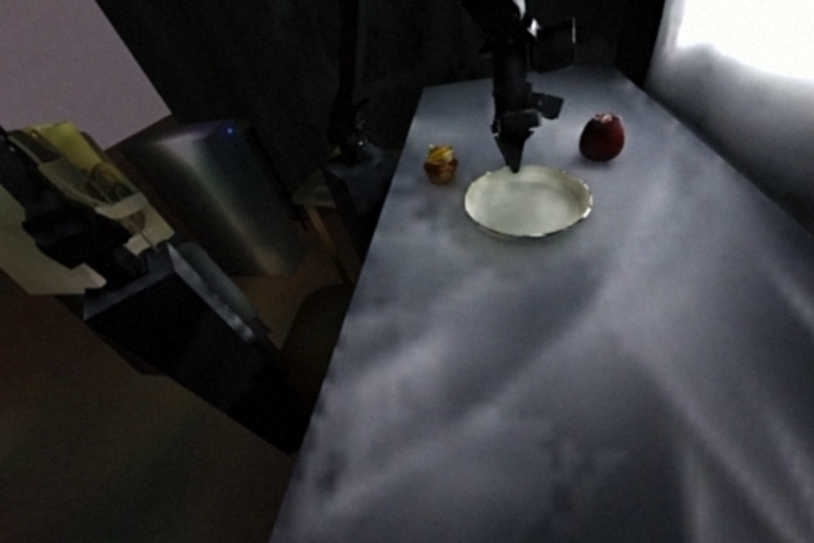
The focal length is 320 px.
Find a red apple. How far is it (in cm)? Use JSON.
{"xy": [595, 143], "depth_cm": 57.1}
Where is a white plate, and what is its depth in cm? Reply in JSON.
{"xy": [509, 196], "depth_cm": 56.6}
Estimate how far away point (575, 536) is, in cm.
24.1
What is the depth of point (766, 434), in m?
0.267
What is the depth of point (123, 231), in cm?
54.9
